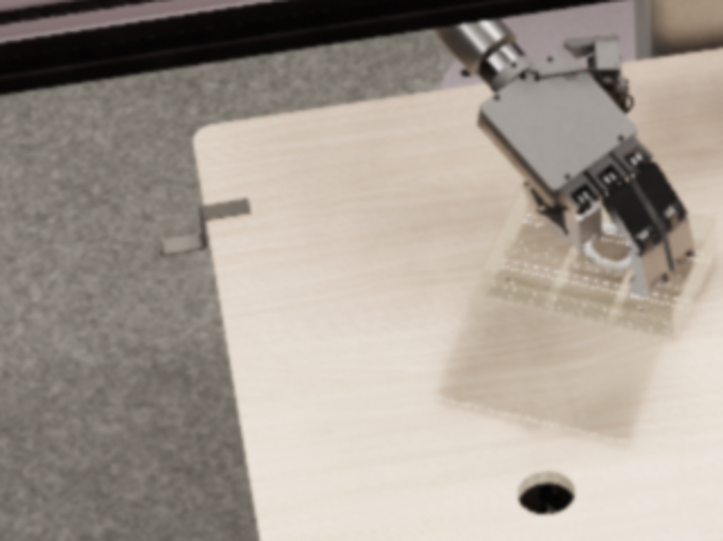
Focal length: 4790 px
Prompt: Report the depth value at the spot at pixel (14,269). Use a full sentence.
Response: Looking through the camera, the spot at pixel (14,269) is about 5.22 m away.

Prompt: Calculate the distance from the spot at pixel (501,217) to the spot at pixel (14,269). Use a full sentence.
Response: distance from the spot at pixel (501,217) to the spot at pixel (14,269) is roughly 1.01 m

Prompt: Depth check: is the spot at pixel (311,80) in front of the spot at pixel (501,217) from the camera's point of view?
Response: no

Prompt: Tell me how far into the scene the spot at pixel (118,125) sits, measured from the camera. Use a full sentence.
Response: Seen from the camera, the spot at pixel (118,125) lies at a depth of 5.37 m.

